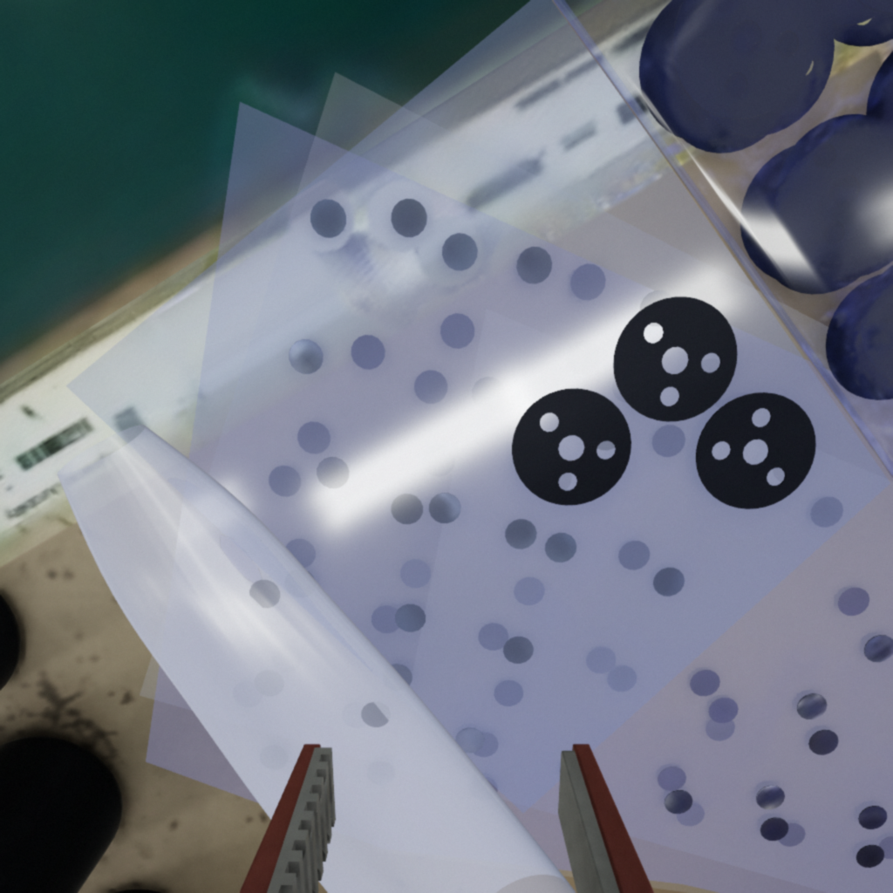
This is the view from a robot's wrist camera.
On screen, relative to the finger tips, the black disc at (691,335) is higher.
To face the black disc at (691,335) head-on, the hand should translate 4 in right and 4 in up.
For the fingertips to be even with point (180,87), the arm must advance 4 in.
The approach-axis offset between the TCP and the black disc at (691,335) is 4 in.
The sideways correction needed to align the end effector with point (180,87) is 4 in left.
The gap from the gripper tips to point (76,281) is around 9 in.
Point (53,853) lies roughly 7 in from the fingertips.
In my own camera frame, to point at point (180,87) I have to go up.
